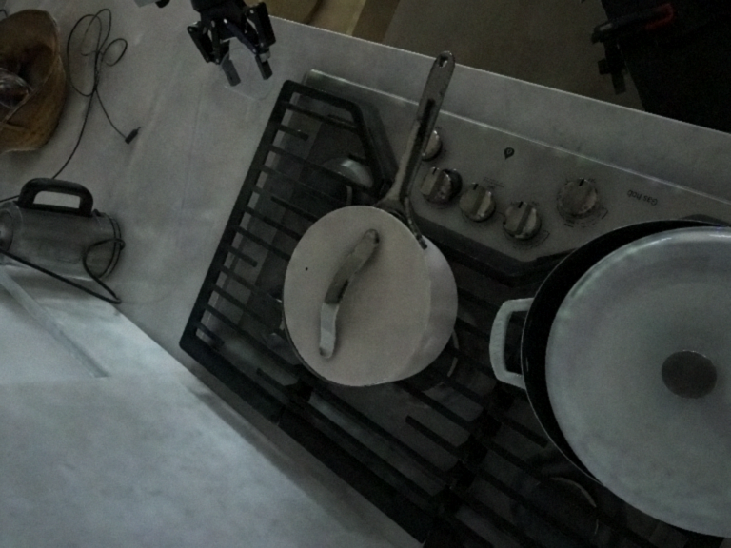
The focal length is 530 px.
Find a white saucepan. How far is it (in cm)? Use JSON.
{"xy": [440, 313], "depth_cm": 58.4}
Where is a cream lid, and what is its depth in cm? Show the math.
Position in the image: (365, 274)
Opposite edges: (357, 205), (357, 386)
Apparent size = 386 - 205 = 181 px
Physical size: about 20.0 cm
Depth = focal length * physical size / apparent size = 530 * 20.0 / 181 = 58.6 cm
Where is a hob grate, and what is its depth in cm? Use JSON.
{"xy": [457, 473], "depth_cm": 65.6}
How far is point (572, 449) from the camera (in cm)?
47.4
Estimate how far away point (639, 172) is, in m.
0.609
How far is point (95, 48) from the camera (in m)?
1.208
